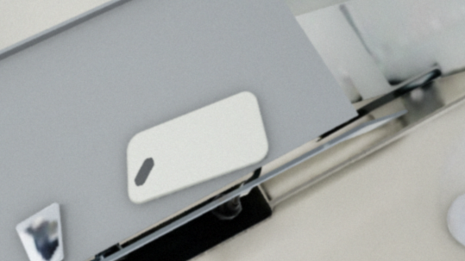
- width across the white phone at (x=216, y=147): 6.6 cm.
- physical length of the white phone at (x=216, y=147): 13.8 cm.
